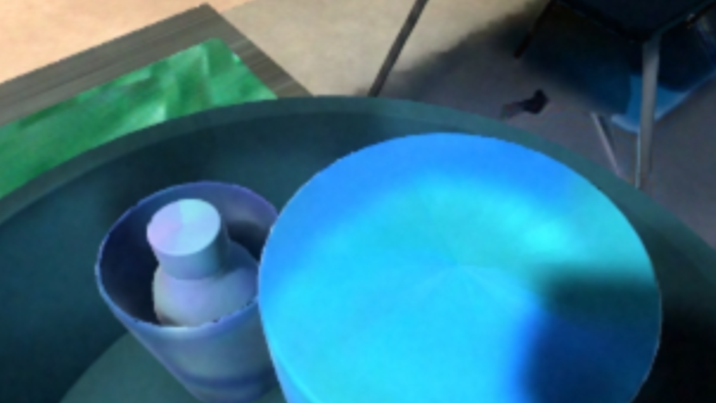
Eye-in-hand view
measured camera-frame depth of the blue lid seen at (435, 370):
11.4 centimeters
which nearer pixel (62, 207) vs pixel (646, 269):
pixel (646, 269)
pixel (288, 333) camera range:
12.0 centimeters
